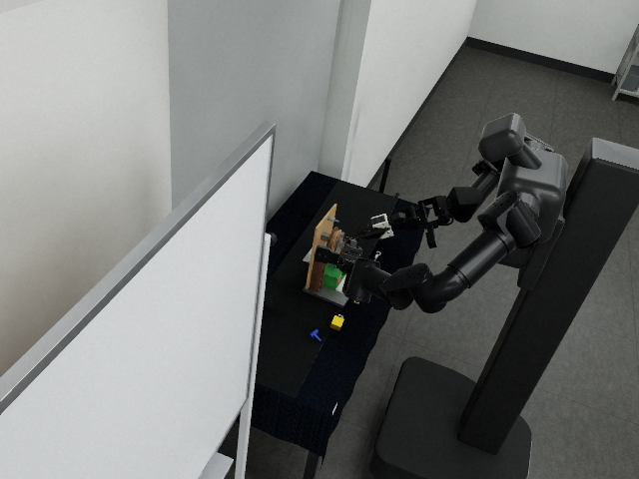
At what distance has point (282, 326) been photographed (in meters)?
2.131

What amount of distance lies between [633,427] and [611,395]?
0.607ft

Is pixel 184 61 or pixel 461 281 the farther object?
pixel 184 61

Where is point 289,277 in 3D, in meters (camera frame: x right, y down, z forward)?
(-0.116, 0.147, 2.332)

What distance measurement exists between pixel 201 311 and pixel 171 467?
14.37 inches

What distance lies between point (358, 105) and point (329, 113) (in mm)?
163

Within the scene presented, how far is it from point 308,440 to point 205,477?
0.558 metres

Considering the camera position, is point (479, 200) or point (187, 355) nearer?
point (187, 355)

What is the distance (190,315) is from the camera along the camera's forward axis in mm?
1065

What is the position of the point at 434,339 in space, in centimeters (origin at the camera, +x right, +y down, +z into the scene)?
(60.1, 52.3, 318.5)

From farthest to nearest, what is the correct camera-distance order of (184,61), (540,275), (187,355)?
1. (540,275)
2. (184,61)
3. (187,355)

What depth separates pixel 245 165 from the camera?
1083 millimetres

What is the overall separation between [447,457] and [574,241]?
3.416 feet

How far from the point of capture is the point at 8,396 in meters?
0.631

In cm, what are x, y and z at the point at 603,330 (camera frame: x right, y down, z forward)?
(158.7, 51.1, 341.5)

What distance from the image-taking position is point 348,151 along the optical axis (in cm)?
326.7

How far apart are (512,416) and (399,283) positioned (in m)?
0.978

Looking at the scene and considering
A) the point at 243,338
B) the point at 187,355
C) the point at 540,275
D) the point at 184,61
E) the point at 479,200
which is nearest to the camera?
the point at 187,355

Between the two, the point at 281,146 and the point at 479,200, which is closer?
the point at 479,200

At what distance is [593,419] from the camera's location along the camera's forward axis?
291.6cm

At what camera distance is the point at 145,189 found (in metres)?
1.434

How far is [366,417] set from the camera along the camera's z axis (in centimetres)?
275.0

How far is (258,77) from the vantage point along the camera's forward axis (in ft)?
7.181
